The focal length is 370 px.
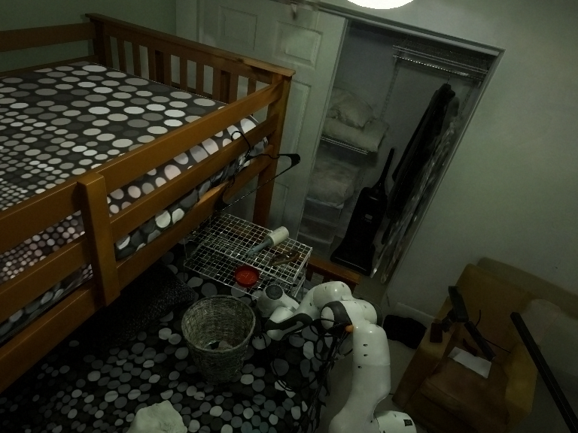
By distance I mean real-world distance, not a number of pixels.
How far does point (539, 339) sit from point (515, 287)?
31.3 centimetres

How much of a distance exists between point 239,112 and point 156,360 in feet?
3.523

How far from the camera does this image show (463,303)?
1.384 metres

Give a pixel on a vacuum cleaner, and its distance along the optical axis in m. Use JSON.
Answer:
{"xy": [366, 215], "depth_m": 3.251}

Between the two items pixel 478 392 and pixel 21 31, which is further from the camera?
pixel 478 392

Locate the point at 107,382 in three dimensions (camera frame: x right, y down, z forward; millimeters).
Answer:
(-699, 641, 1447)

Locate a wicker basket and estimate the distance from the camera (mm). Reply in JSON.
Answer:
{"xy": [231, 358], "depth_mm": 1414}

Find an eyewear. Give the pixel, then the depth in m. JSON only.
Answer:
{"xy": [279, 259], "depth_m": 1.620}

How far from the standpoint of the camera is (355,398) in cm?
106.1

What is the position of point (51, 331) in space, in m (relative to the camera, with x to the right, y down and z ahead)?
(-0.535, 0.259, 0.844)

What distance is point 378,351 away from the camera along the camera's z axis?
1070mm

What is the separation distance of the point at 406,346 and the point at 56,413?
2267 mm

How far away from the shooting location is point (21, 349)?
782 millimetres

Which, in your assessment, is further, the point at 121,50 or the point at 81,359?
the point at 121,50

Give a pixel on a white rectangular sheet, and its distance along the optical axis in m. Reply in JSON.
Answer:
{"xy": [484, 364], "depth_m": 2.222}

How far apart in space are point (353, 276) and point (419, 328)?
1.257 metres

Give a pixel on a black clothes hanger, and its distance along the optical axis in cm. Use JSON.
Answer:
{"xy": [295, 158], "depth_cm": 151.8}

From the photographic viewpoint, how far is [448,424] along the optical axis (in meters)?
2.153

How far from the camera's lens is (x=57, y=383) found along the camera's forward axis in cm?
139.9

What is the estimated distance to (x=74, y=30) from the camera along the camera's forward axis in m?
1.712

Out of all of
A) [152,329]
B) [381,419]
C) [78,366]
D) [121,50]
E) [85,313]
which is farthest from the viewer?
[121,50]

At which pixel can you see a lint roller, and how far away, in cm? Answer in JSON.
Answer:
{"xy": [273, 240], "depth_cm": 167.3}

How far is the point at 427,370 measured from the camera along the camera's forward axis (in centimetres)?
209.9
